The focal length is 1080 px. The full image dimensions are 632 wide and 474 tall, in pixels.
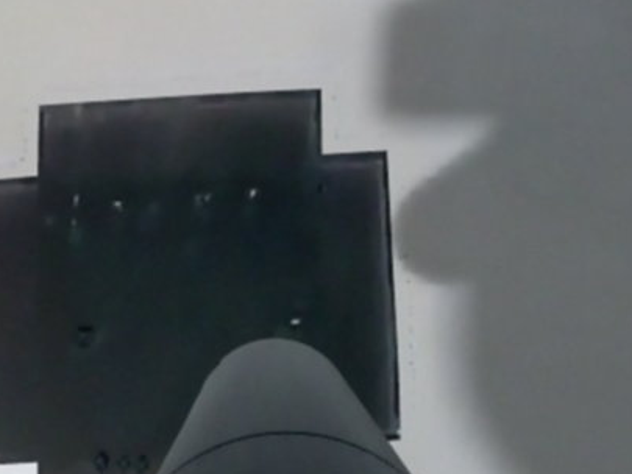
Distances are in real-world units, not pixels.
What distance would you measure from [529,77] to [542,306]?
0.08 m

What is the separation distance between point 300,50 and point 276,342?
7.37 inches

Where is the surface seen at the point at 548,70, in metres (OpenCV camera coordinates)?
(0.082, -0.059, 0.388)

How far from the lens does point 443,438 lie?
37.9cm

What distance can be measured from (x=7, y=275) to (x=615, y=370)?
0.716ft

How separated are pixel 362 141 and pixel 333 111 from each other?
0.59 inches

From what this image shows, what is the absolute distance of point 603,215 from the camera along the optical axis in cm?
38.5

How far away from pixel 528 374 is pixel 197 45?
16.6 cm

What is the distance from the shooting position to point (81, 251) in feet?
1.26

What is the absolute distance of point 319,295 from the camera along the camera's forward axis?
0.38 metres

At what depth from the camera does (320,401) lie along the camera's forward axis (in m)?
0.13

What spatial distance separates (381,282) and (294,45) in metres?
0.09

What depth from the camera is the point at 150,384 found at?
380mm

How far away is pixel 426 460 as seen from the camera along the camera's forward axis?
0.38 meters

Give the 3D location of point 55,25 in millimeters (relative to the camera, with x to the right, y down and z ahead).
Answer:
(-95, -77, 388)

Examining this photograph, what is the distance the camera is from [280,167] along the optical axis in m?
0.39

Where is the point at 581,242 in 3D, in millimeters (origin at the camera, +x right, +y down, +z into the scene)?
(93, 2, 384)

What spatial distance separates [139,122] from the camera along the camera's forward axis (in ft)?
1.27
